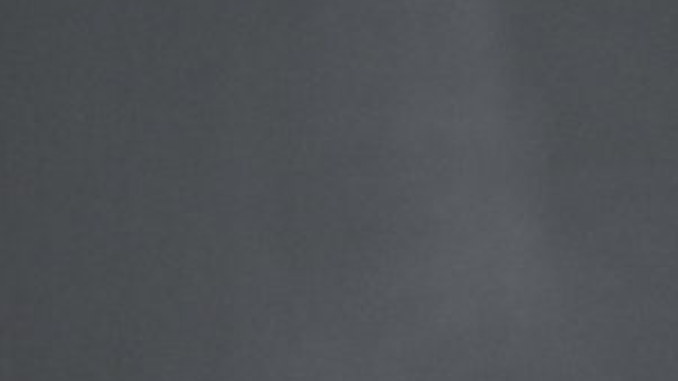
> how far away is the surface at (39, 114) from the surface at (289, 280)
In centimetres, please. Answer in JSON.
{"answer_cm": 2.1}
> how far away is the surface at (48, 107) from the surface at (128, 28)
In centimetres, please. Answer in JSON.
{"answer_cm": 0.8}
> how far away is the surface at (17, 266) from the surface at (146, 352)
In centimetres, please. Answer in JSON.
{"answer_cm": 1.1}
